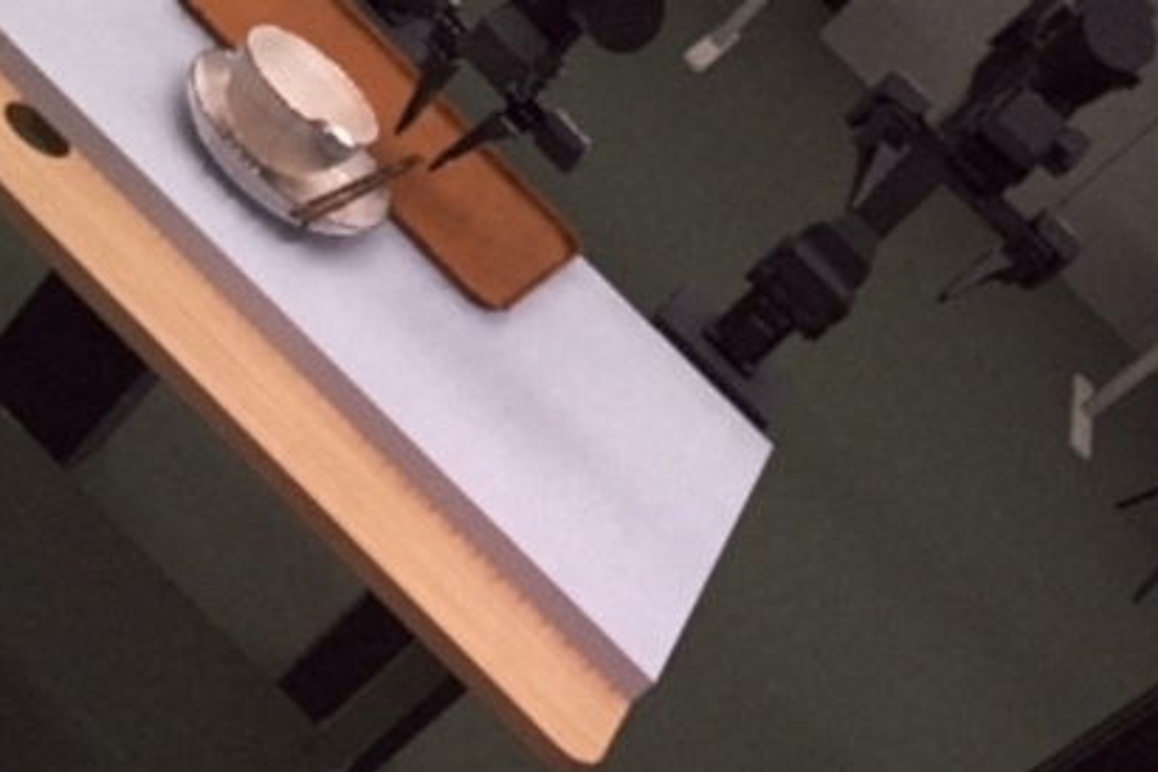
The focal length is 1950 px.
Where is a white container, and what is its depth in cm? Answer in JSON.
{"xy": [260, 114], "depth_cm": 134.8}
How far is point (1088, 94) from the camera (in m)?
1.37
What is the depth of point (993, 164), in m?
1.39
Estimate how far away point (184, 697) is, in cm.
147.9
